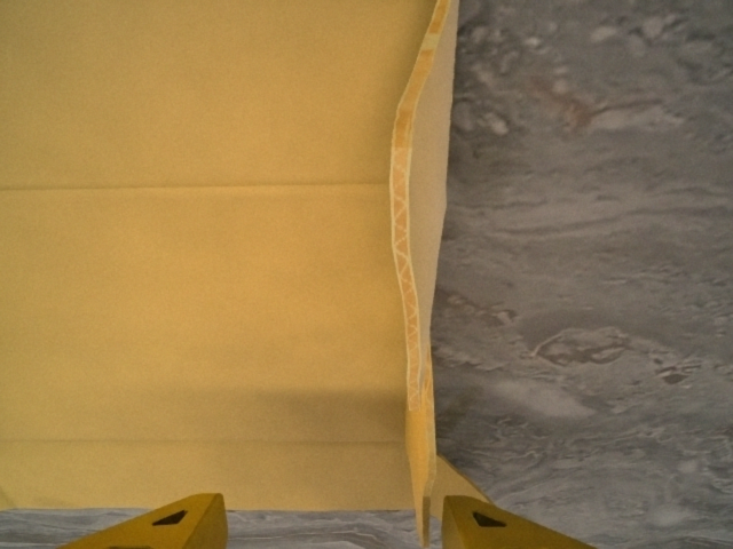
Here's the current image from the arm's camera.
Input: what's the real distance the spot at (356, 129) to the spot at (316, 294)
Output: ~0.042 m
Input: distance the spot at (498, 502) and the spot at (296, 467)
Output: ~0.083 m
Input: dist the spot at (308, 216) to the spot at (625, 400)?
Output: ~0.109 m
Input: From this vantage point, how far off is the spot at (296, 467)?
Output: ~0.184 m
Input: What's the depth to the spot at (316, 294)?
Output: ~0.121 m
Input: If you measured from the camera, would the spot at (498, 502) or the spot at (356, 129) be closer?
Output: the spot at (356, 129)
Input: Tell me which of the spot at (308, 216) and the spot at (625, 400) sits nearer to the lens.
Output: the spot at (308, 216)
